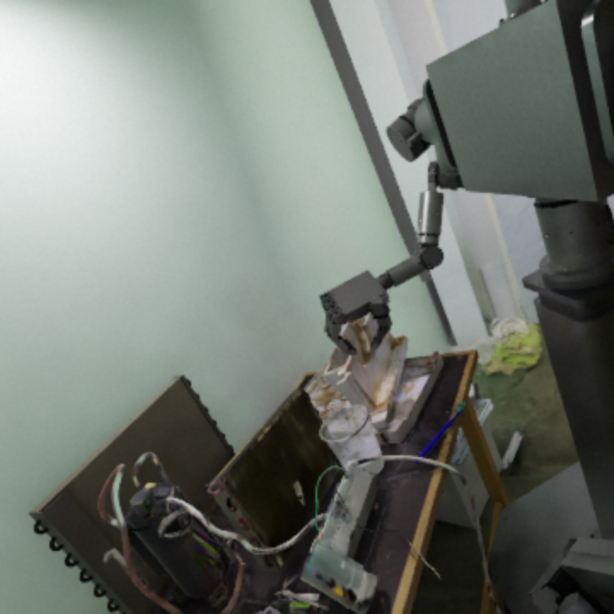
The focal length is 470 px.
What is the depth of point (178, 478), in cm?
102.2
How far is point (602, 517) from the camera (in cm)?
97.8
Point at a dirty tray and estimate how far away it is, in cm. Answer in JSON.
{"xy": [428, 369], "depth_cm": 127.1}
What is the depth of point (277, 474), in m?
0.89
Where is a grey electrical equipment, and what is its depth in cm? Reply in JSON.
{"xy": [326, 555], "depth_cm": 73.0}
